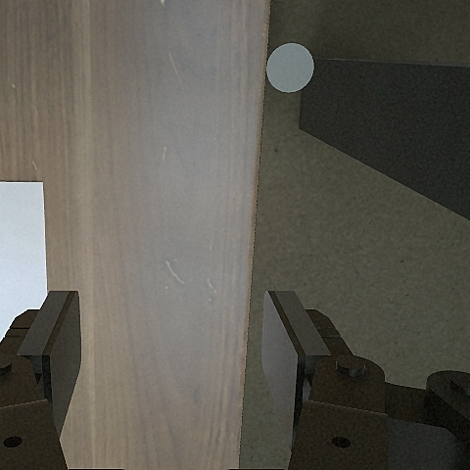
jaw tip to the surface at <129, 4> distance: 27.0 cm
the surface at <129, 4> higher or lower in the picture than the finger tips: higher
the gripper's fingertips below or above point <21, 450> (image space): above
